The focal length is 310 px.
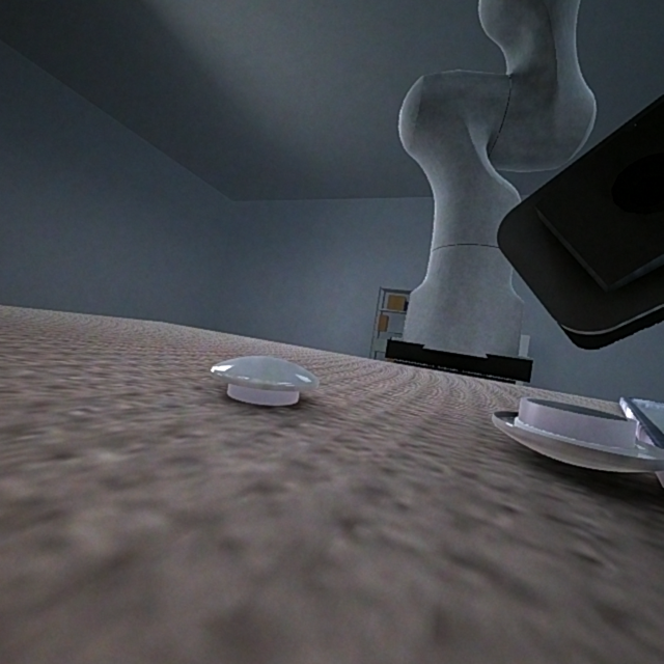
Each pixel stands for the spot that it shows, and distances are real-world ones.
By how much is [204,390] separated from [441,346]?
1.141 ft

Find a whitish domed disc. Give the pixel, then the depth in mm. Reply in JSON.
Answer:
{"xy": [561, 433], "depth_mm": 58}

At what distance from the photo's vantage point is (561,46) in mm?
357

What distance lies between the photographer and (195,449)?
0.045m

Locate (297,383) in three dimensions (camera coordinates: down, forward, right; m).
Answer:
(0.013, 0.075, -0.008)

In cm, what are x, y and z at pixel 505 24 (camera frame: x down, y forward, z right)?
(-37.3, 37.2, 21.1)

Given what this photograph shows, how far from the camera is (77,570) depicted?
2.2 centimetres

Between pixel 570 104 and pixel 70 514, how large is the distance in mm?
562

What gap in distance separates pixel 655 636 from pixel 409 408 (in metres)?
0.074

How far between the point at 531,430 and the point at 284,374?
0.180ft

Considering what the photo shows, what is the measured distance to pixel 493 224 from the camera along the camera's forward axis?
1.264 ft

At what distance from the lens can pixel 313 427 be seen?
64 millimetres

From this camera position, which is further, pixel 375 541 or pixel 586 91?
pixel 586 91

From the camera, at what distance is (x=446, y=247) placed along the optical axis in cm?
40.9

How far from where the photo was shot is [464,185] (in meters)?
0.398

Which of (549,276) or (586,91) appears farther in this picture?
(586,91)

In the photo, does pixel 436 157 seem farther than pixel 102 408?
Yes

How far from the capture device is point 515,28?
1.214 feet
